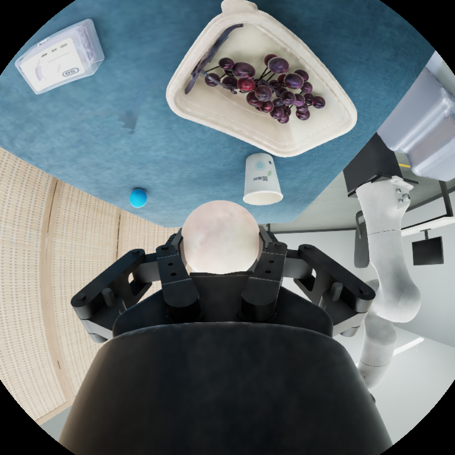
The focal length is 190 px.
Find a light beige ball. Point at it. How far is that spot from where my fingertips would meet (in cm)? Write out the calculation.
Where the fingertips would meet: pixel (221, 238), depth ~ 15.5 cm
Light beige ball: pixel (223, 240), depth ~ 11.7 cm
Ahead = object depth - fingertip depth = 11.7 - 15.5 = -3.8 cm
Right of the fingertips ~ 0.2 cm
Down from the fingertips ~ -0.1 cm
Total distance = sqrt(ahead**2 + right**2 + down**2) = sqrt((-3.8)**2 + 0.2**2 + (-0.1)**2) = 3.8 cm
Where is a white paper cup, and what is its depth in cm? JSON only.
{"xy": [260, 170], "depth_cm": 31.3}
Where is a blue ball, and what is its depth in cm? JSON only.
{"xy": [140, 197], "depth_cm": 44.7}
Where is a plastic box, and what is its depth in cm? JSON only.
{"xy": [93, 61], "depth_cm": 9.2}
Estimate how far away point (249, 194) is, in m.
0.31
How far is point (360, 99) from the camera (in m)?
0.17
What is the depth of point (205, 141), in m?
0.29
